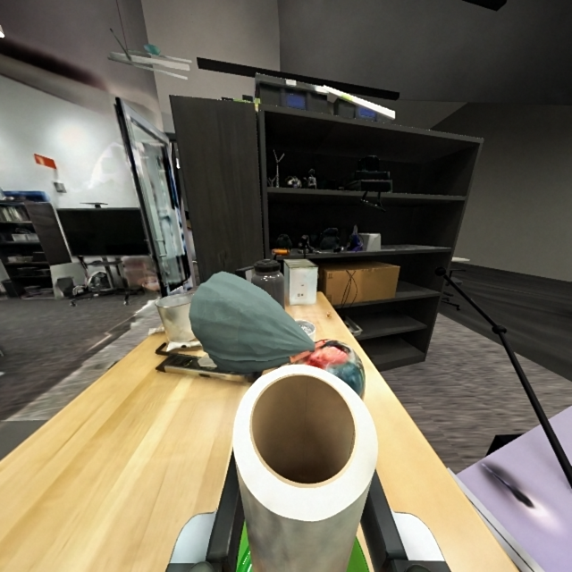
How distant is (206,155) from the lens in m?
0.88

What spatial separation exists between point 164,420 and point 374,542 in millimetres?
349

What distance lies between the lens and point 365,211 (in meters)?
1.61

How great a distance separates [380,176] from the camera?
1.22 meters

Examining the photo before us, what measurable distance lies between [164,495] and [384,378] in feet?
5.93

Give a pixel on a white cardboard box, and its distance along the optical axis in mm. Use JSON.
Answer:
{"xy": [294, 283], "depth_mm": 687}

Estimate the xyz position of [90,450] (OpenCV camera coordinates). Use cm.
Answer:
(-27.5, 23.2, 25.1)

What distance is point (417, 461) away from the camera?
9.38 inches

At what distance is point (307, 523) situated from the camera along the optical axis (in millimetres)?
46

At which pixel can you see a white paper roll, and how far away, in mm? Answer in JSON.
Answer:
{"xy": [298, 430], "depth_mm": 103}

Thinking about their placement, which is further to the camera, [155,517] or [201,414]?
[201,414]

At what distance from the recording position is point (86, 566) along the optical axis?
165 millimetres

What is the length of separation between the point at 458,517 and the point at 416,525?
253 mm

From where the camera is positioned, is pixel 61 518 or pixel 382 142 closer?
pixel 61 518

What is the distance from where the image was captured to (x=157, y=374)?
1.255 feet

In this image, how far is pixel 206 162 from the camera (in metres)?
0.88

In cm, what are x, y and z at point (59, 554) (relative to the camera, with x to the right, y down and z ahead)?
(-21.8, 25.8, 17.1)

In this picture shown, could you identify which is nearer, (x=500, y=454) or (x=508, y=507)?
(x=508, y=507)

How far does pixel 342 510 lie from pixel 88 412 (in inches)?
18.18
